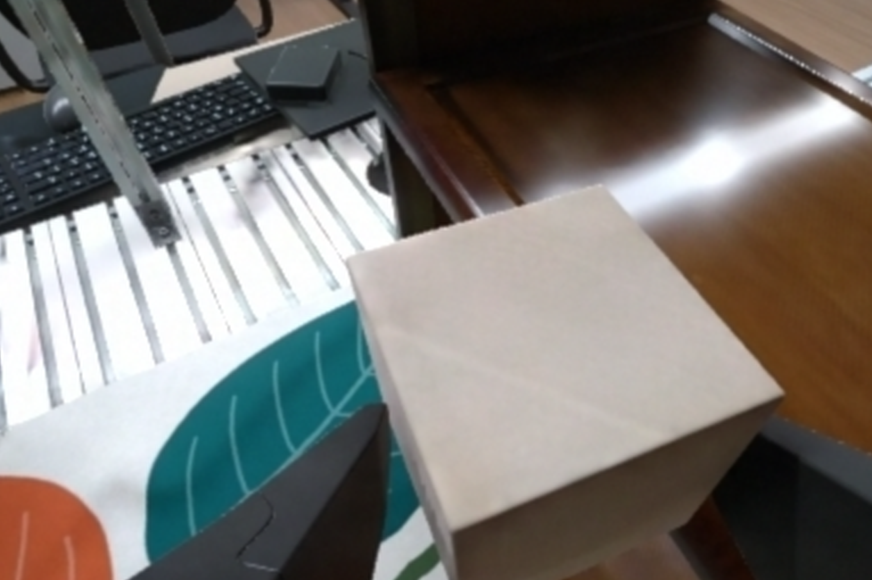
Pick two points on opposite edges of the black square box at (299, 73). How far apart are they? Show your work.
Actual span ≈ 8.0 cm
Endpoints: (271, 72), (336, 75)
Span in the image = √((336 - 271)² + (75 - 72)²) = 65 px
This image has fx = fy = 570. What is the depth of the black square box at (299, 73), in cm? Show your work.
Depth = focal length · actual span / span in the image = 570 · 8.0 / 65 = 70.2 cm
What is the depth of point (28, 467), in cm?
42.4
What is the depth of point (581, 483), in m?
0.07
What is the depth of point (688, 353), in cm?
8.1
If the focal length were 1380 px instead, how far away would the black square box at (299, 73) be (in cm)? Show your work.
Depth = focal length · actual span / span in the image = 1380 · 8.0 / 65 = 169.8 cm
